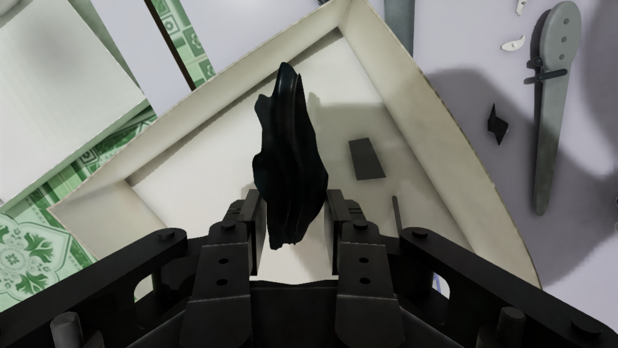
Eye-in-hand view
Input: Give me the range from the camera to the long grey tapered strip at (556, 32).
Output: Roughly 0.231m
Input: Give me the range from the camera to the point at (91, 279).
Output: Roughly 0.088m
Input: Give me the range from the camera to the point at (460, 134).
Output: Roughly 0.191m
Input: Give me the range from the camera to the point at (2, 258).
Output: Roughly 0.576m
